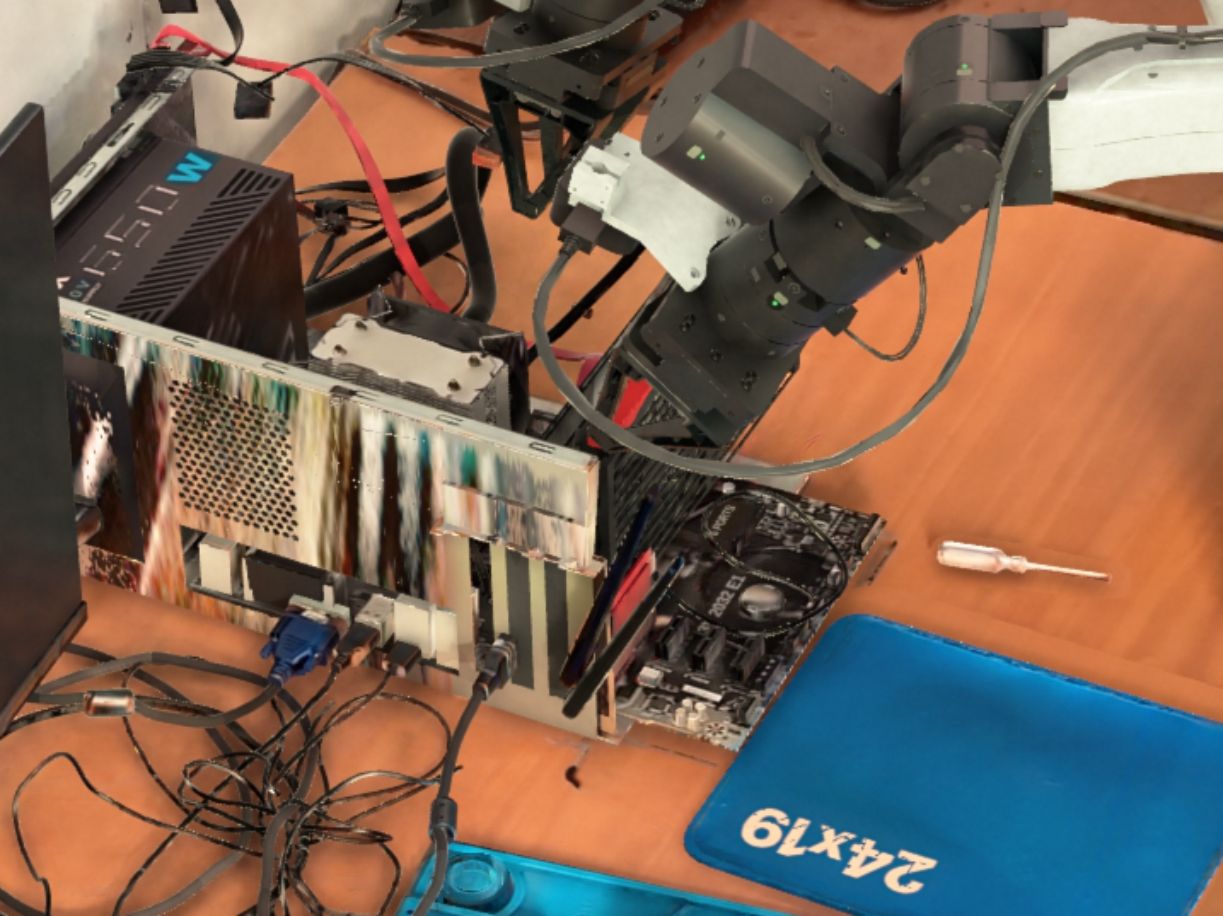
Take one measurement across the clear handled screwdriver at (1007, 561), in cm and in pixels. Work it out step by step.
Actual span ≈ 8.8 cm
Opposite edges: (938, 551), (1110, 578)
Span in pixels = √((1110 - 938)² + (578 - 551)²) = 174 px
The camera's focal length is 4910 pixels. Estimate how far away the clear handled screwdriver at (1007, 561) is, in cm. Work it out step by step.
Depth = focal length · actual span / span in pixels = 4910 · 8.8 / 174 = 248.3 cm
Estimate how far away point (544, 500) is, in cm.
233.9
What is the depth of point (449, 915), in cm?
232.6
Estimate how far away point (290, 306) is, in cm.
255.7
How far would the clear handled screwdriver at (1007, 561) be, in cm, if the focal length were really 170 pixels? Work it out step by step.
Depth = focal length · actual span / span in pixels = 170 · 8.8 / 174 = 8.6 cm
